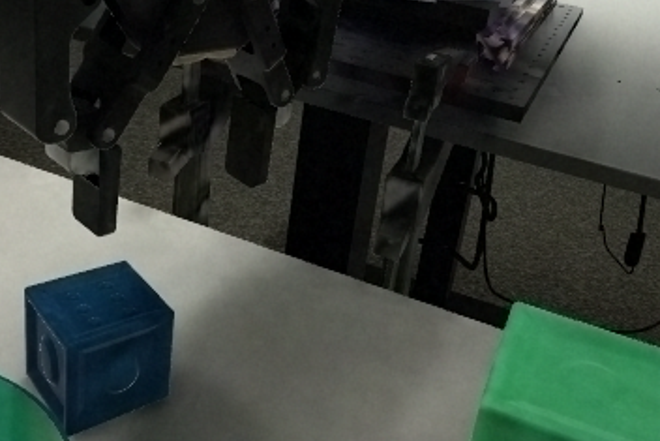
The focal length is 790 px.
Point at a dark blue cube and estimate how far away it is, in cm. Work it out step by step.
Location: (104, 349)
Opposite edges: (81, 272), (120, 416)
Apparent size = √((120 - 81)² + (416 - 272)²) = 149 px
Actual size ≈ 7.4 cm
Depth = focal length × actual size / apparent size = 790 × 7.4 / 149 = 39.2 cm
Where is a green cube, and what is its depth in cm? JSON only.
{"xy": [569, 410], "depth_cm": 20.5}
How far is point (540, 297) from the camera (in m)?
1.74
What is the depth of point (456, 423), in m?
0.42
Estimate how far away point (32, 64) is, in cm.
24.5
